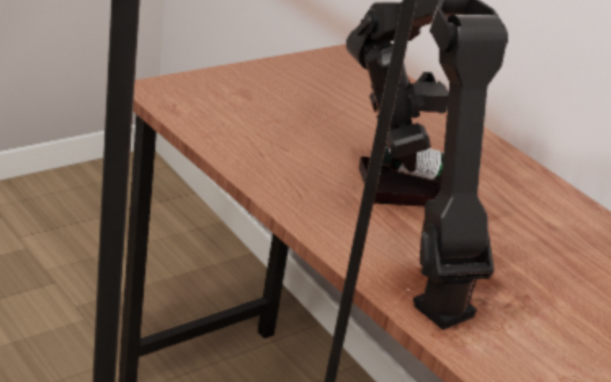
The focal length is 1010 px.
1. closest to cam between pixel <46, 113> and pixel <376, 139>? Reply in plain English.
Of pixel <46, 113> and pixel <376, 139>, the lower depth value goes to pixel <376, 139>.
2. Pixel <97, 56> — depth in metres? Reply in plain English.
In camera coordinates, pixel <97, 56> has a depth of 2.90 metres.
3. Which one is deeper in the image, pixel <157, 182> or pixel <451, 62>? Reply in plain English.
Of pixel <451, 62> and pixel <157, 182>, the one with the larger depth is pixel <157, 182>.
